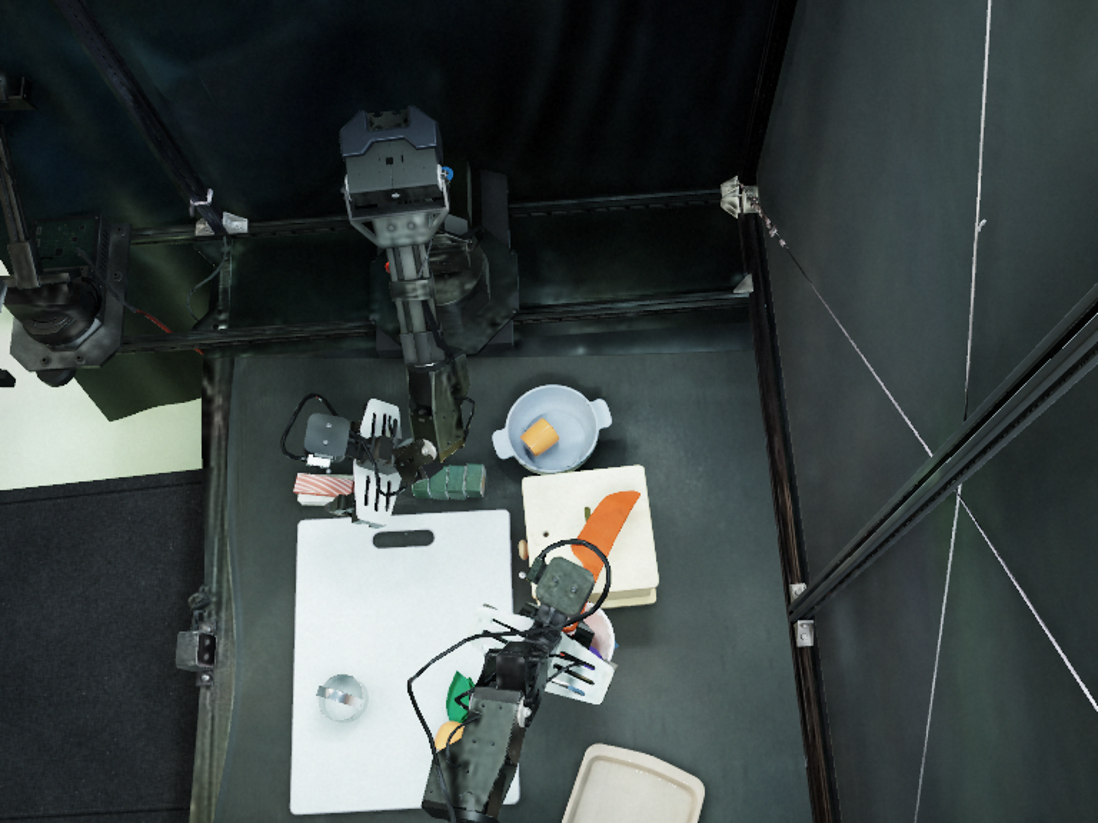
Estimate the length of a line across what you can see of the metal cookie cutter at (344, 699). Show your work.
Actual span ≈ 6.0 cm
Edges: (326, 681), (360, 715)
Apparent span = √((360 − 326)² + (715 − 681)²) = 48 px
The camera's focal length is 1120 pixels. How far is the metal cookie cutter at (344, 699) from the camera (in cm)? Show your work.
Depth = focal length × actual span / apparent span = 1120 × 6.0 / 48 = 140.0 cm
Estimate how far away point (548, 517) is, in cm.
134.2
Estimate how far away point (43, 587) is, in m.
1.595
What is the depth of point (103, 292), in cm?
156.1
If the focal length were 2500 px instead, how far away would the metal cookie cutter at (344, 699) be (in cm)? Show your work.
Depth = focal length × actual span / apparent span = 2500 × 6.0 / 48 = 312.5 cm
